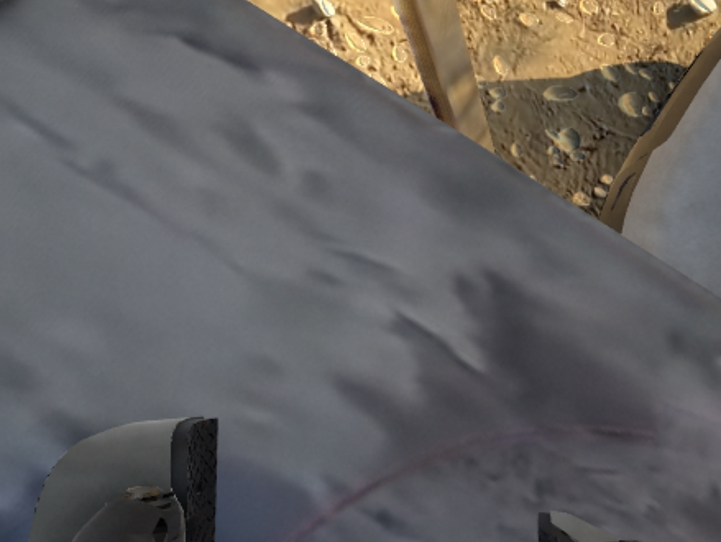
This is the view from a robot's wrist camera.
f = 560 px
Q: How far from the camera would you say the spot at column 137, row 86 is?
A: The spot at column 137, row 86 sits about 22.2 centimetres away.
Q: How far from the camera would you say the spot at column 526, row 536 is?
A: The spot at column 526, row 536 sits about 19.0 centimetres away.
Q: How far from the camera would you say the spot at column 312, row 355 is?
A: The spot at column 312, row 355 sits about 20.2 centimetres away.
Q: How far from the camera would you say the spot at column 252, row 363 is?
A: The spot at column 252, row 363 sits about 20.2 centimetres away.
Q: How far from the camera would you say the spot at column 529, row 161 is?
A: The spot at column 529, row 161 sits about 101.0 centimetres away.
